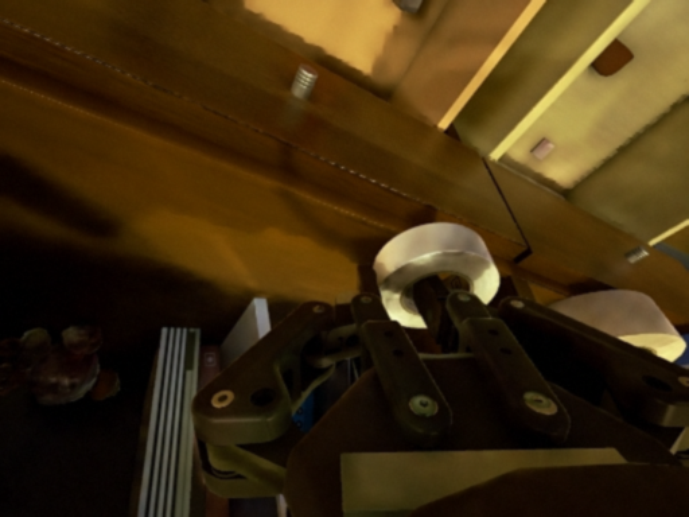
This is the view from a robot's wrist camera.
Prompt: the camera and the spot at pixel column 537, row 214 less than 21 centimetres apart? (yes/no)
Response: no

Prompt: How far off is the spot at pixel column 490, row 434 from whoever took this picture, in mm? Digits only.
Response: 71

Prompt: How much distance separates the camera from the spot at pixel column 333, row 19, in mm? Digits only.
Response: 398

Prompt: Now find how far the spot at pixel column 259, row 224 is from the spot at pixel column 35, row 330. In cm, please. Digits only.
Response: 21.9

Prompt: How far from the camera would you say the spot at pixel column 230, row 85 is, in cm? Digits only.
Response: 16.9

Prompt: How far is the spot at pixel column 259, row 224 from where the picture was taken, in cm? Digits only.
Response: 18.3

